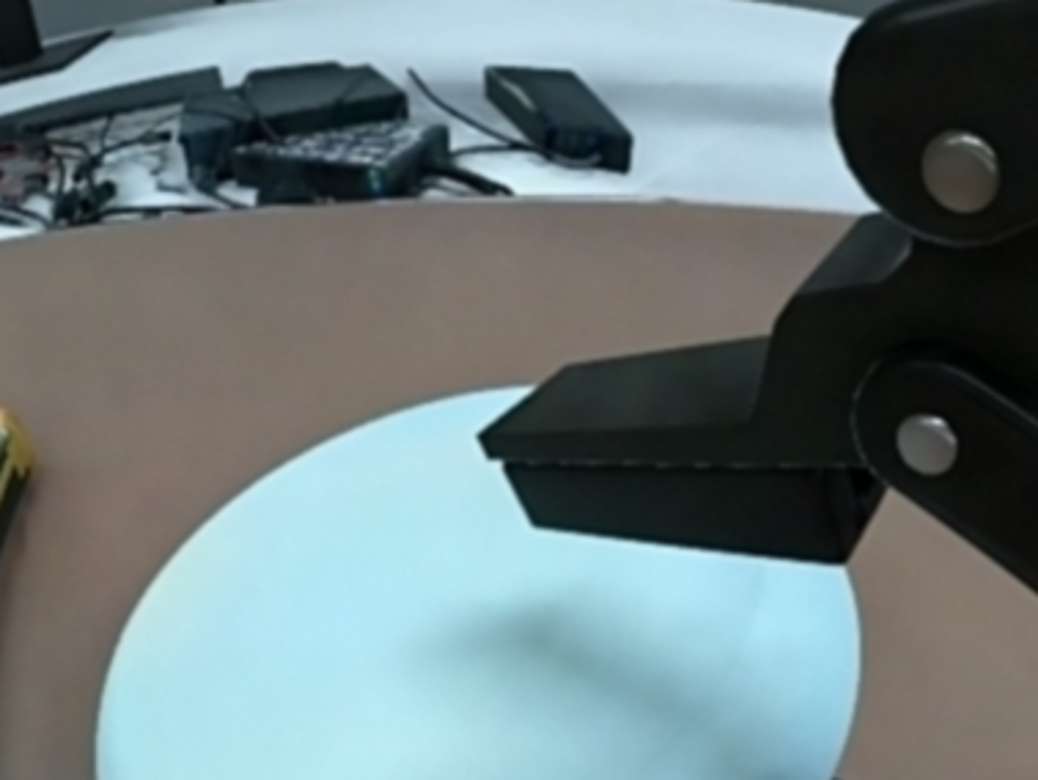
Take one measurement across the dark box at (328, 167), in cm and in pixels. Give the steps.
Actual span ≈ 13.8 cm
Opposite edges: (236, 181), (450, 150)
Span in pixels = sqrt((450 - 236)^2 + (181 - 150)^2) = 216 px
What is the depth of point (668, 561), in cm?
12.7
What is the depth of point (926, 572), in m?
0.20
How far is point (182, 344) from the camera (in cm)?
30.7
